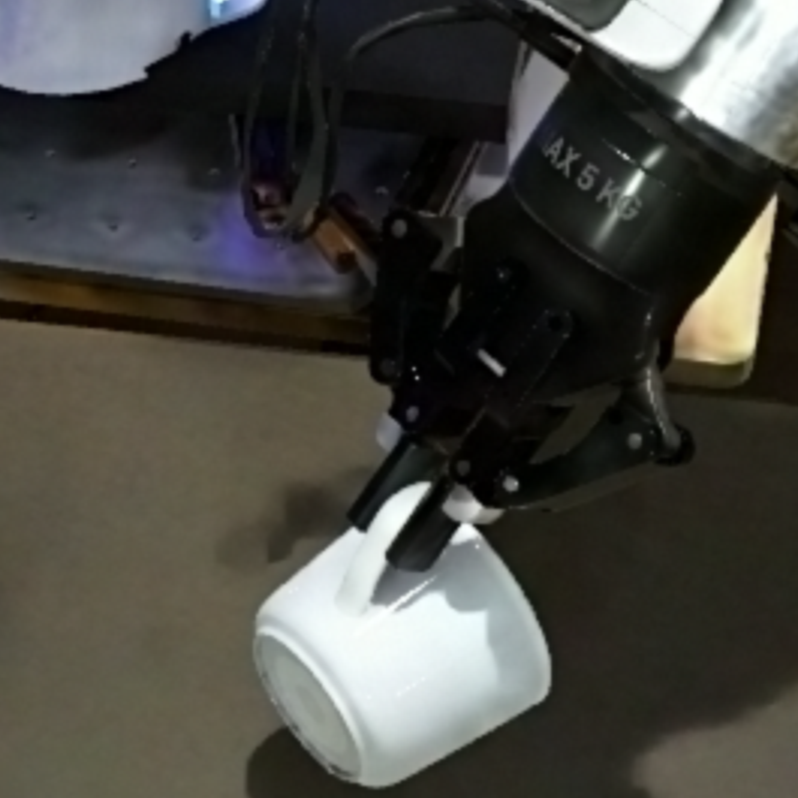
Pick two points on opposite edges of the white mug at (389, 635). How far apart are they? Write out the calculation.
Actual size ≈ 8.3 cm
Endpoints: (325, 550), (469, 742)
Size in pixels = sqrt((469 - 325)^2 + (742 - 550)^2) = 240 px
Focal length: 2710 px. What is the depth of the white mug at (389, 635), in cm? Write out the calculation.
Distance from the camera = focal length * actual size / size in pixels = 2710 * 8.3 / 240 = 93.7 cm
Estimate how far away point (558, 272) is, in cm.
86.8
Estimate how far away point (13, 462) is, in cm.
111.1
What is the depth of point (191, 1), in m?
1.252
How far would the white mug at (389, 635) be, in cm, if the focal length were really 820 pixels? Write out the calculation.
Distance from the camera = focal length * actual size / size in pixels = 820 * 8.3 / 240 = 28.4 cm
